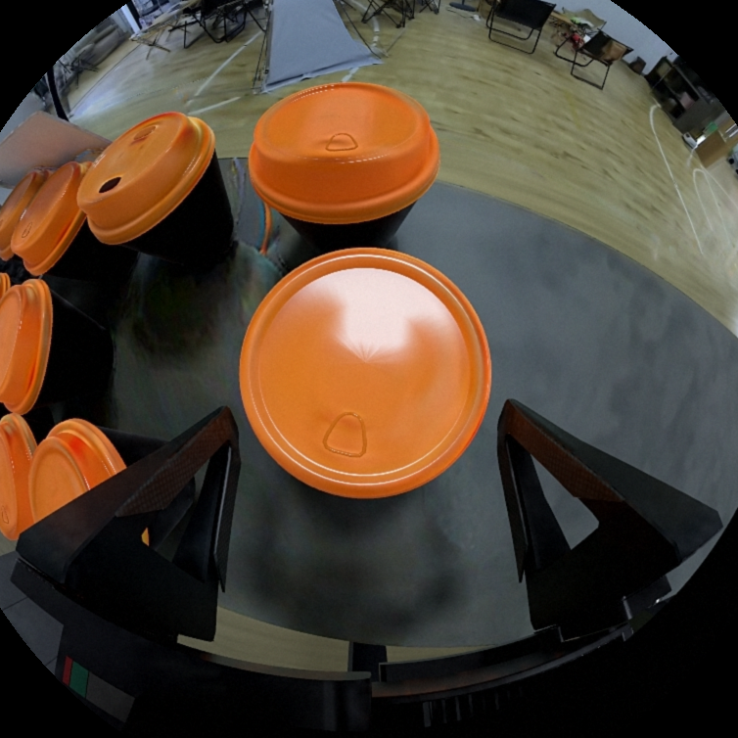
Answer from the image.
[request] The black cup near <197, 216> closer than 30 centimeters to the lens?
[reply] Yes.
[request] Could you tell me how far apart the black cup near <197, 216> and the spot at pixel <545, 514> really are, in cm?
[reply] 20.9 centimeters.
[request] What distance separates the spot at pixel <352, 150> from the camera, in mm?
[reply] 90 millimeters.
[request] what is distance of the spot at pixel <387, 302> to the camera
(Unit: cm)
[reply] 8.9 centimeters.
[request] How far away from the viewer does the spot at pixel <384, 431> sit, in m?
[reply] 0.081 meters.
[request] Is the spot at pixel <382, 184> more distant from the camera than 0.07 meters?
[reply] Yes.
